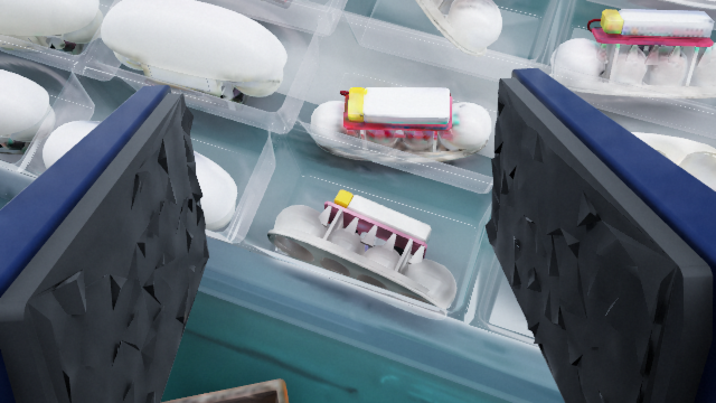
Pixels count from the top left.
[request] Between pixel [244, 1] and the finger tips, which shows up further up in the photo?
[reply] pixel [244, 1]
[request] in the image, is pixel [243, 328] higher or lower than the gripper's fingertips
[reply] lower
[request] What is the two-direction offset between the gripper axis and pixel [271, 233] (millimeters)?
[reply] left by 21 millimeters / down by 57 millimeters
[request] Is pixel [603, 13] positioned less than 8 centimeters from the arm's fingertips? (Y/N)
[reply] N
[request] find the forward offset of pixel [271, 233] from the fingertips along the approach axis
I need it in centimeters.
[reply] 8.9 centimeters
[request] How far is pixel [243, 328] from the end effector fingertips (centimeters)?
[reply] 13.4 centimeters
